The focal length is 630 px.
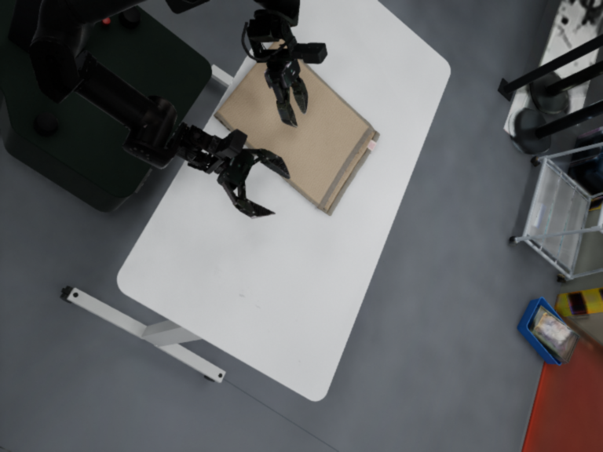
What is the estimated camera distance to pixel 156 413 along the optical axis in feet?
7.03

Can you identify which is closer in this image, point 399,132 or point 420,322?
point 399,132

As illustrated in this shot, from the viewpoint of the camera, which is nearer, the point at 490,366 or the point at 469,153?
the point at 490,366

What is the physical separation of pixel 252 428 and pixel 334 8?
147.9cm

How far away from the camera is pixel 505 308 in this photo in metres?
3.11

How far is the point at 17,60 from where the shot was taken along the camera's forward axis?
184.9 cm

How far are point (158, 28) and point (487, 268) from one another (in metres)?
1.92

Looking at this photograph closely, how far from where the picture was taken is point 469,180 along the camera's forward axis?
3.18 m

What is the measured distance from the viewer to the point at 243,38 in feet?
4.84

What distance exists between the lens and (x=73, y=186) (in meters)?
1.97

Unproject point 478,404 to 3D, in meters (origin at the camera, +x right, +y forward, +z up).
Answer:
(0.809, 2.885, -0.816)

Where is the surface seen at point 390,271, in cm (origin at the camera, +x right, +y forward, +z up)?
(39.4, 279.3, -20.3)

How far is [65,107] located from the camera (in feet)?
6.20

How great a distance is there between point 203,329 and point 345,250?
459 mm

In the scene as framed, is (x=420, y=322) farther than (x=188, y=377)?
Yes

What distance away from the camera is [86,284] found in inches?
83.40

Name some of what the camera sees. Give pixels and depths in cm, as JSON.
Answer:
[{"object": "blue bin", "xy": [525, 322], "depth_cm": 308.9}, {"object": "rolling cart", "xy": [560, 233], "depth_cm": 299.6}]

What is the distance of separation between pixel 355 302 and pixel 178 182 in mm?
566
